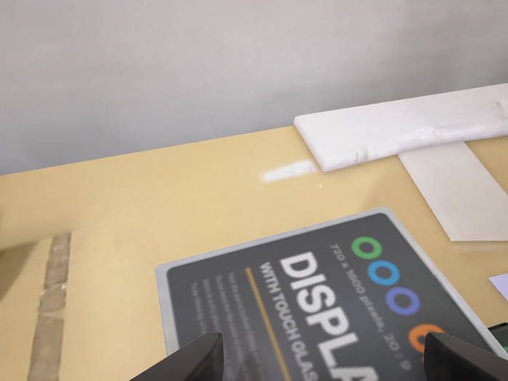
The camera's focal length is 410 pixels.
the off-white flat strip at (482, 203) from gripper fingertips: 0.424 m
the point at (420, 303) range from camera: 0.140 m
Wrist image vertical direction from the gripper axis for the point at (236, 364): Down
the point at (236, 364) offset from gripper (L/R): Left: 0.024 m
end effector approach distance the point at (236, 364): 0.018 m
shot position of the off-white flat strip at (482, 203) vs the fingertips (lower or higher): Higher
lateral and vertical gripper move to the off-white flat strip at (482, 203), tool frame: Right: 0.214 m / down: 0.023 m
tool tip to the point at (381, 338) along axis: 0.025 m
